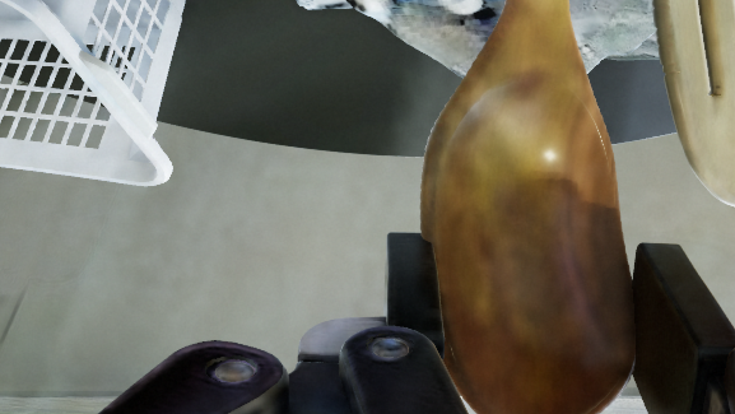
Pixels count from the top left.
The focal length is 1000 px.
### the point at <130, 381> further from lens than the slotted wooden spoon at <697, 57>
Yes

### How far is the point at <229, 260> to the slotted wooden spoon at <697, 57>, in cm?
125.4 cm

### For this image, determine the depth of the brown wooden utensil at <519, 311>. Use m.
0.164 m

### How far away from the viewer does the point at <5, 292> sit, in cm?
184.5 cm

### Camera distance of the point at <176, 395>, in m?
0.111 m

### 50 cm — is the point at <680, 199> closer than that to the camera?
No

